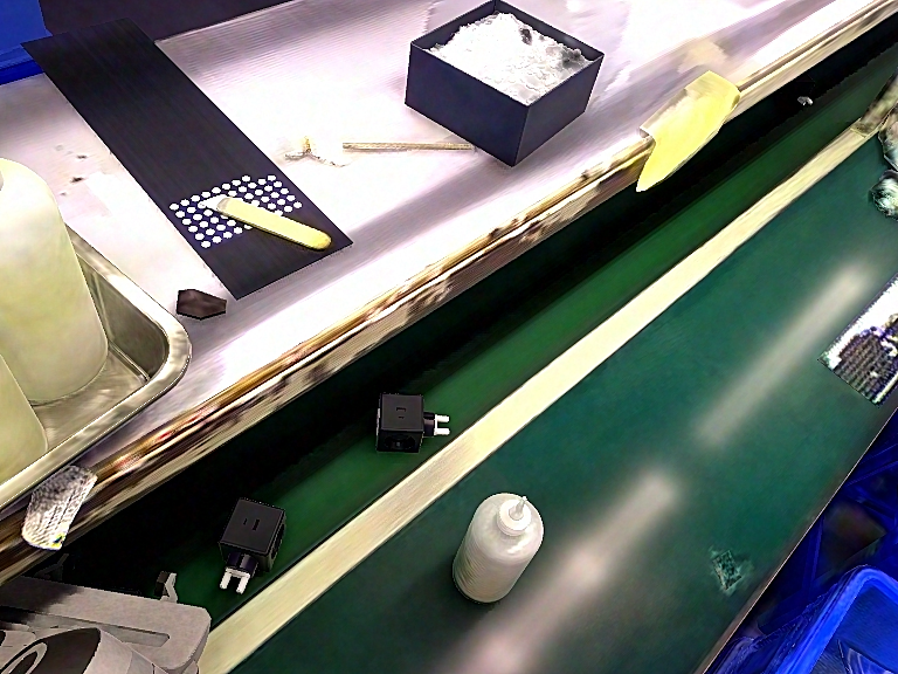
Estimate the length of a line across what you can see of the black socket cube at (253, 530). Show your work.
Real size ≈ 8.1 cm
Edge pixels: (236, 576), (264, 504)
Size in pixels = √((264 - 236)² + (576 - 504)²) = 77 px
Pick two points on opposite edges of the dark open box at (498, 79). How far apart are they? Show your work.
Real size ≈ 17.8 cm
Edge pixels: (419, 37), (574, 119)
Size in pixels = √((574 - 419)² + (119 - 37)²) = 175 px
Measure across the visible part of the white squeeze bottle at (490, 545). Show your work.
Real size ≈ 7.2 cm
Edge pixels: (466, 533), (527, 564)
Size in pixels = √((527 - 466)² + (564 - 533)²) = 68 px
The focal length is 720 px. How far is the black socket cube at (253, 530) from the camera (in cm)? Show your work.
Depth = focal length × real size / size in pixels = 720 × 8.1 / 77 = 75.7 cm
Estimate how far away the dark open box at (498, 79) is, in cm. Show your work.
Depth = focal length × real size / size in pixels = 720 × 17.8 / 175 = 73.2 cm
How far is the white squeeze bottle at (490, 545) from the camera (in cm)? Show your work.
Depth = focal length × real size / size in pixels = 720 × 7.2 / 68 = 76.2 cm
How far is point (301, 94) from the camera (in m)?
0.715
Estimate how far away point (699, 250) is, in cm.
127.6
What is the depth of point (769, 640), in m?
1.164
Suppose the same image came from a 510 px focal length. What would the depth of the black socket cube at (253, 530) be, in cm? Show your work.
Depth = focal length × real size / size in pixels = 510 × 8.1 / 77 = 53.6 cm
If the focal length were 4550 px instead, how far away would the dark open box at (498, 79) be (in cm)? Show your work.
Depth = focal length × real size / size in pixels = 4550 × 17.8 / 175 = 462.8 cm
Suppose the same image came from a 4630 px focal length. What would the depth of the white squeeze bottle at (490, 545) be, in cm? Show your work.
Depth = focal length × real size / size in pixels = 4630 × 7.2 / 68 = 490.2 cm
